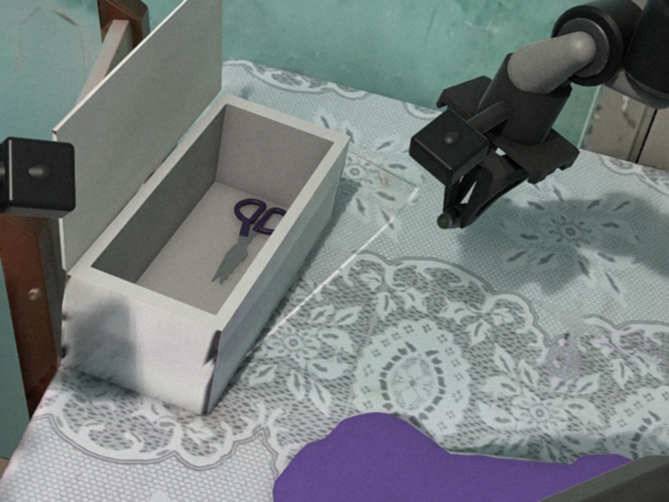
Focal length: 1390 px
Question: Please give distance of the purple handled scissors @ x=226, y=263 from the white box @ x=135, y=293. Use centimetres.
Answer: Estimated: 18.2 centimeters.

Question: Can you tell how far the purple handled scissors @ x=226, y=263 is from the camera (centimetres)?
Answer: Its depth is about 120.7 centimeters.

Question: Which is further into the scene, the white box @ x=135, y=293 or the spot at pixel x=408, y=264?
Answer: The spot at pixel x=408, y=264, by depth.

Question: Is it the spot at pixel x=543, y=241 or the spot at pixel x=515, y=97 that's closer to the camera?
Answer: The spot at pixel x=515, y=97 is nearer.

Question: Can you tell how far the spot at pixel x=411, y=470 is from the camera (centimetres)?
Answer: Around 106.5 centimeters.

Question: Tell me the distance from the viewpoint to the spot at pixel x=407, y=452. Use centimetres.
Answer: That's 107.9 centimeters.

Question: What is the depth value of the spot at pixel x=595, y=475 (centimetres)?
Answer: Looks like 109.2 centimeters.

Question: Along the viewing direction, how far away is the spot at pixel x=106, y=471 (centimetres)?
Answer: Somewhere near 102.5 centimeters.

